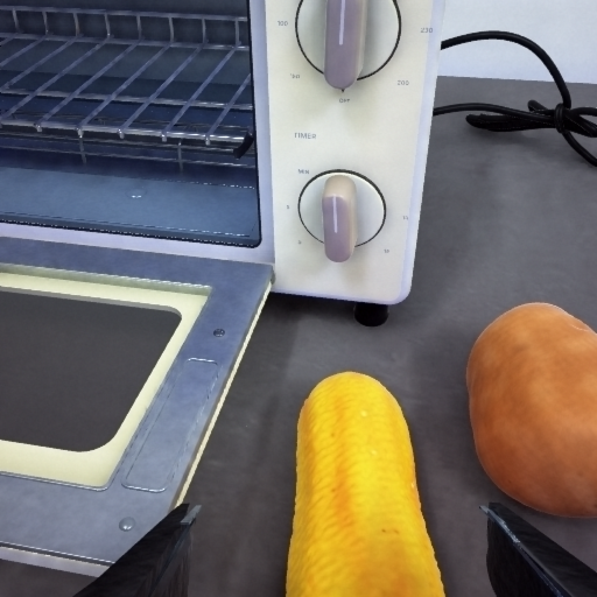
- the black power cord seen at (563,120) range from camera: 471mm
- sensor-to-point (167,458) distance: 211mm
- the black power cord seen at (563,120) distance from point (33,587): 439mm
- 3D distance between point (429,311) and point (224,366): 141mm
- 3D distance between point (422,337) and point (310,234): 86mm
